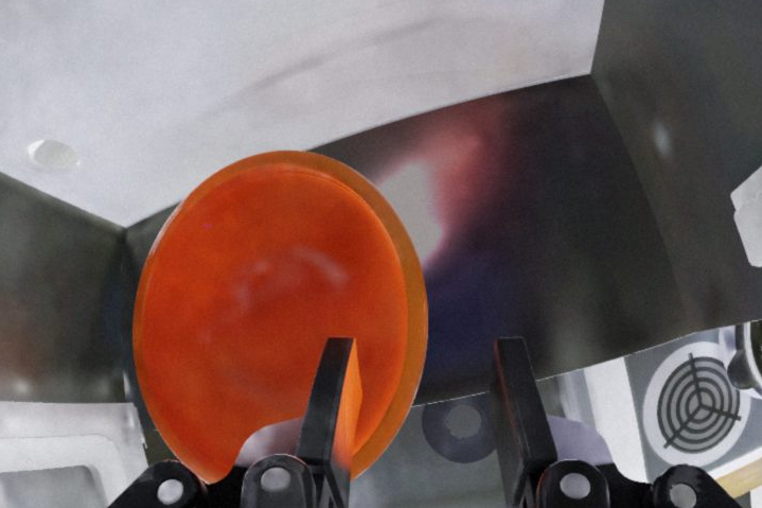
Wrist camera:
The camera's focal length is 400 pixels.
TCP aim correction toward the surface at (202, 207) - 8.1 cm left, 2.9 cm up
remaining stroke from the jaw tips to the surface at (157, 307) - 2.7 cm
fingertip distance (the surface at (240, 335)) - 9.3 cm
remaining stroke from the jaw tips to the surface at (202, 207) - 4.6 cm
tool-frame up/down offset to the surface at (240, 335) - 2.7 cm down
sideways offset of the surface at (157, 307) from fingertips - 10.0 cm left
